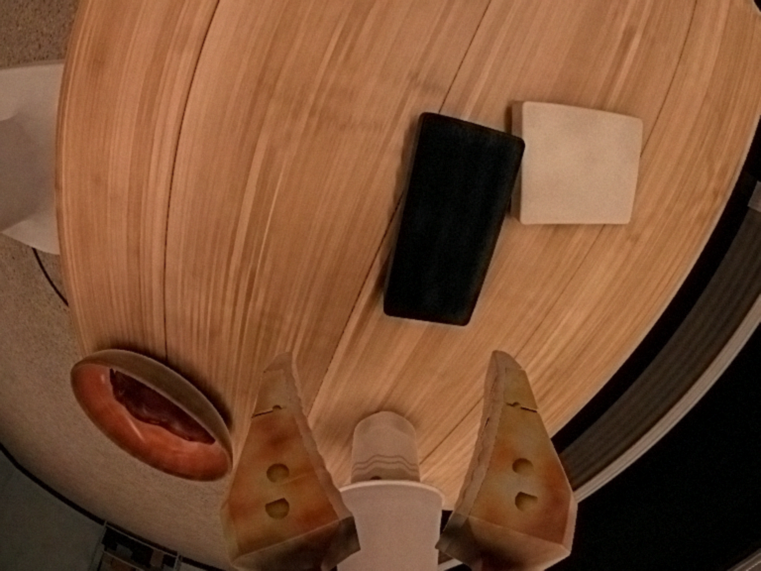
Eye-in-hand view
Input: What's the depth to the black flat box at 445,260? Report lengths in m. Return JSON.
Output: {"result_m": 0.199}
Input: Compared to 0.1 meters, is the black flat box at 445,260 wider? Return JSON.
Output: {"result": false}
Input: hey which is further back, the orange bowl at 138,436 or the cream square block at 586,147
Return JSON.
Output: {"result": "orange bowl"}
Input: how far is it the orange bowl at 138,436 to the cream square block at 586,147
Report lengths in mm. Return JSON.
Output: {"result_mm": 546}
